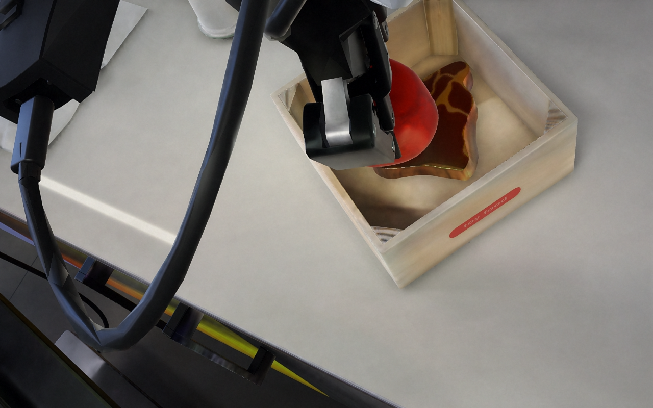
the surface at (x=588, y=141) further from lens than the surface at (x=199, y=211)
Yep.
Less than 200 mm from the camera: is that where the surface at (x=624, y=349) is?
Nope.
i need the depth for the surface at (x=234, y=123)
Approximately 136 mm.
